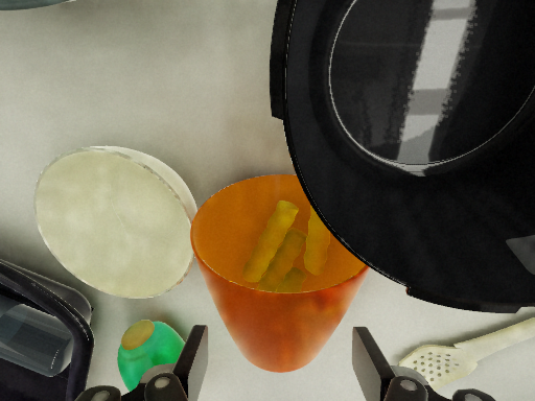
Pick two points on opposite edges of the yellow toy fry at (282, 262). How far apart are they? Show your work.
Physical size ≈ 1.1 cm
Edge pixels: (273, 257), (291, 267)
Size in the image = √((291 - 273)² + (267 - 257)²) = 21 px
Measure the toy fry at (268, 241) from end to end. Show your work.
Physical size ≈ 5.0 cm
Edge pixels: (248, 281), (290, 202)
Size in the image = √((290 - 248)² + (281 - 202)²) = 89 px
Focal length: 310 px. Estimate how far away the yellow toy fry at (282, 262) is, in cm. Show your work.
Distance = focal length × physical size / size in the image = 310 × 1.1 / 21 = 16.2 cm
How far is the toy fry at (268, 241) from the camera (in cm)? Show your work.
Distance = focal length × physical size / size in the image = 310 × 5.0 / 89 = 17.4 cm
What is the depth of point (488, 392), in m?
0.207
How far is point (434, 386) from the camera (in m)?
0.204
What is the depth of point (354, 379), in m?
0.219
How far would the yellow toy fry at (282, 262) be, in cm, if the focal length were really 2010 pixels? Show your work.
Distance = focal length × physical size / size in the image = 2010 × 1.1 / 21 = 105.3 cm
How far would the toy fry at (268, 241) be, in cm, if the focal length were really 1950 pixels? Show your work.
Distance = focal length × physical size / size in the image = 1950 × 5.0 / 89 = 109.6 cm
